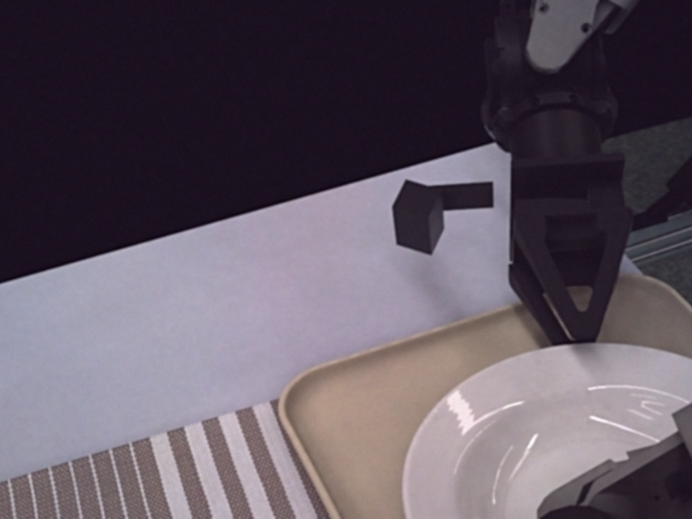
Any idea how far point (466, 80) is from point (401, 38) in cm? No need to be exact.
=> approximately 15 cm
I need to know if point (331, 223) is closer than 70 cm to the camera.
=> no
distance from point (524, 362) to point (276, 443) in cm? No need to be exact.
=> approximately 16 cm
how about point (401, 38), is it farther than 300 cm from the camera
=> no
